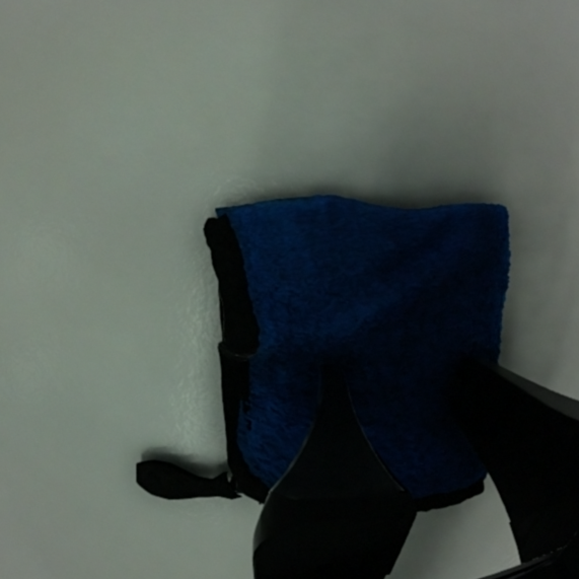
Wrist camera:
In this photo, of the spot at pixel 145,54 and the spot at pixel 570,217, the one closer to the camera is the spot at pixel 145,54.
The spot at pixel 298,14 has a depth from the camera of 111 millimetres.
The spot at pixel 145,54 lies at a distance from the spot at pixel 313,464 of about 132 millimetres.
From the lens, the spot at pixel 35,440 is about 126 millimetres away.
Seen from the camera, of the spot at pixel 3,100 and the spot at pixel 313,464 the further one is the spot at pixel 3,100.
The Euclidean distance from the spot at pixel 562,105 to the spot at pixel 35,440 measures 264 millimetres.
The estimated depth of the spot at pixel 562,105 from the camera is 124 millimetres.
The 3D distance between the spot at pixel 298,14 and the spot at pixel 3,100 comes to 113 millimetres.
